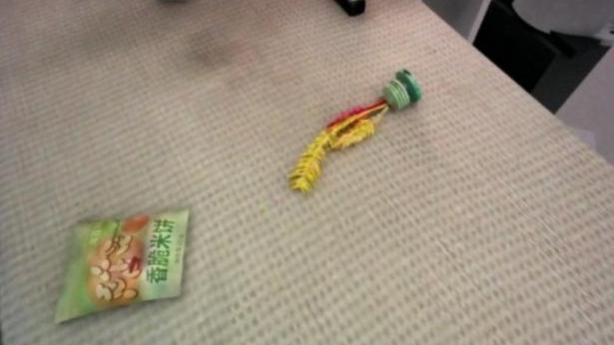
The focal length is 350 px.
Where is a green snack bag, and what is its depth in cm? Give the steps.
Pixel: (153, 269)
Edges: (64, 272), (182, 257)
Span in pixels = √((182 − 64)² + (272 − 257)²) = 119 px
Physical span ≈ 10.8 cm
Depth = focal length × physical span ÷ span in pixels = 350 × 10.8 ÷ 119 = 31.8 cm
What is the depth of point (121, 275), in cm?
30.9
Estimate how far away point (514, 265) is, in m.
0.335
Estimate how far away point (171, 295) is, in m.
0.314
